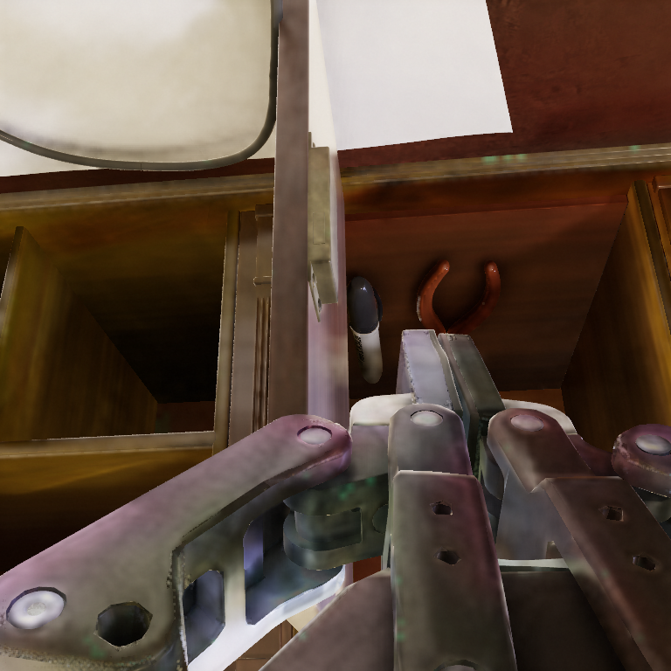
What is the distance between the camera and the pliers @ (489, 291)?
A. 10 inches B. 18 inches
B
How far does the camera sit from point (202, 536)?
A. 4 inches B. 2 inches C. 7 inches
A
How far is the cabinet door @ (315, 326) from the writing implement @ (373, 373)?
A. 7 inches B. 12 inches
B
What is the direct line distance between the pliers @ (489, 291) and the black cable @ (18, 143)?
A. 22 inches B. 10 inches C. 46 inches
B
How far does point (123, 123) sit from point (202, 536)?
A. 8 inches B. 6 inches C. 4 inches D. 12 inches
D
